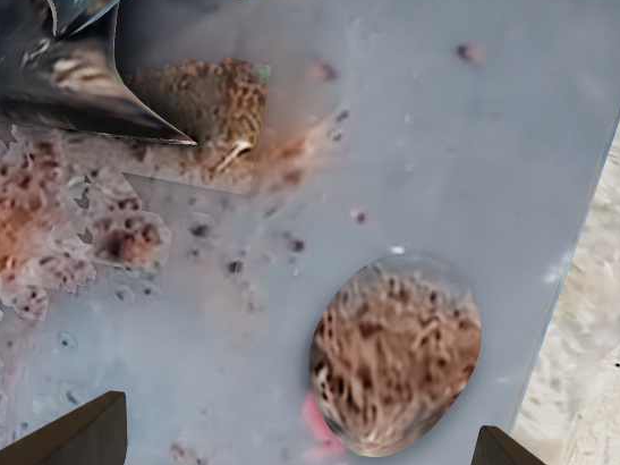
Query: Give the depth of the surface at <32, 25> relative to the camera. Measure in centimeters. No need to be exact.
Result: Looks like 20 cm.
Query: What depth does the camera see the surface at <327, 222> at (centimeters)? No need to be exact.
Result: 22 cm.
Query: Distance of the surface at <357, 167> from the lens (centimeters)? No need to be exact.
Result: The surface at <357, 167> sits about 22 cm away.
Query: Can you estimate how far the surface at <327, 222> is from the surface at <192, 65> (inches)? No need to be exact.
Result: That's roughly 3 in.
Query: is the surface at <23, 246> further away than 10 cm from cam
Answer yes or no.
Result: Yes.
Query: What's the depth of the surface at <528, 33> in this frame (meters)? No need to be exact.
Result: Close to 0.21 m.
